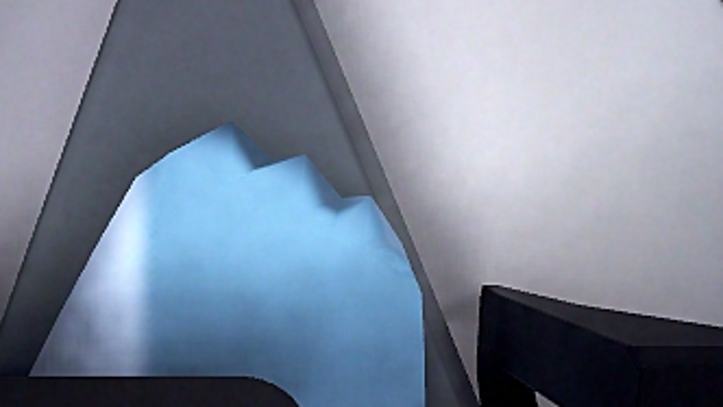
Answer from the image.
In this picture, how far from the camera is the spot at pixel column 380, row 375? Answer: Around 6.3 inches.
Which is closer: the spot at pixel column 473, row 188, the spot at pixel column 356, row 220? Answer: The spot at pixel column 356, row 220.
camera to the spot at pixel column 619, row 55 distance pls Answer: Around 7.3 inches.
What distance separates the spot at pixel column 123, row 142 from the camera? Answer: Around 6.1 inches.
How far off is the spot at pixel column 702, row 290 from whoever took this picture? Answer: Around 7.9 inches.
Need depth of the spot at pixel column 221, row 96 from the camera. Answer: Around 6.0 inches.
